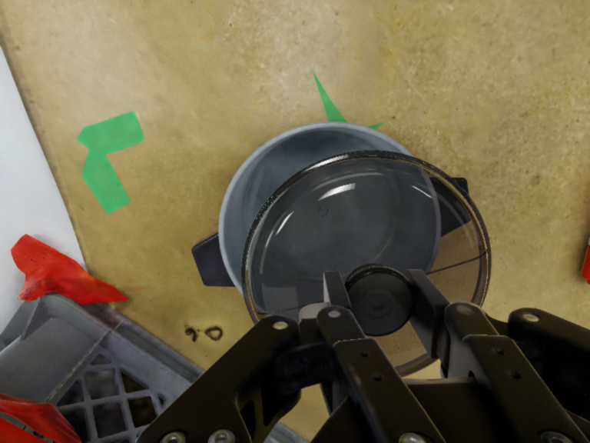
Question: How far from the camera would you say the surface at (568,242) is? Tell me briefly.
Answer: 10.5 inches.

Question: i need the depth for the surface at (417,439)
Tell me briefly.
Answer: Roughly 2.6 inches.

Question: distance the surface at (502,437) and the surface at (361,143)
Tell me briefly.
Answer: Around 7.7 inches.

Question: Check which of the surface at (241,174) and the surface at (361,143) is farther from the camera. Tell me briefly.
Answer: I'd go with the surface at (361,143).

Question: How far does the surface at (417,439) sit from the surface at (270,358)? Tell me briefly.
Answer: Roughly 1.9 inches in a straight line.

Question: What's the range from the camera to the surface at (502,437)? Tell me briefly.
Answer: About 2.9 inches from the camera.

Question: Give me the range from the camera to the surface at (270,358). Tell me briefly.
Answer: It's about 4.1 inches away.

